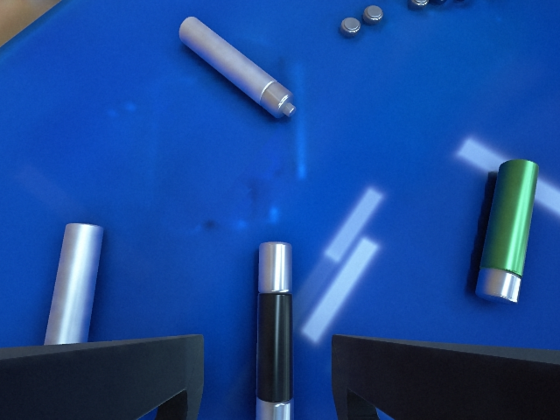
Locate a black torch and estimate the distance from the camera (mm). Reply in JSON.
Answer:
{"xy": [278, 285], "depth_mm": 101}

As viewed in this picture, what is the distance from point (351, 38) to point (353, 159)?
6.7 centimetres

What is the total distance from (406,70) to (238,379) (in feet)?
0.506

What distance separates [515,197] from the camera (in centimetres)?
11.4

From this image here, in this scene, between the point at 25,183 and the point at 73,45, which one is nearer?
the point at 25,183

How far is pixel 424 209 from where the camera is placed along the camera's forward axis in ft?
0.407

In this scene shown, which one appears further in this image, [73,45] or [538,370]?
[73,45]

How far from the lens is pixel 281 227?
12.0 cm

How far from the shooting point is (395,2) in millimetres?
155

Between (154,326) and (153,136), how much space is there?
0.081 m

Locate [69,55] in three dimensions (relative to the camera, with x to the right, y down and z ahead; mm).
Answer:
(-104, -77, 140)

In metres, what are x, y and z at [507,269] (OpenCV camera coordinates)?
(0.080, 0.021, 0.105)

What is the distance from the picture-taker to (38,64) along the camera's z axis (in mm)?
138

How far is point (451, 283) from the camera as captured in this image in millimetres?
116

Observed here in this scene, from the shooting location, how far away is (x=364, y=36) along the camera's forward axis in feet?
0.487

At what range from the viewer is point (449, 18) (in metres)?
0.153

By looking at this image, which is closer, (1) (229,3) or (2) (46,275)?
(2) (46,275)
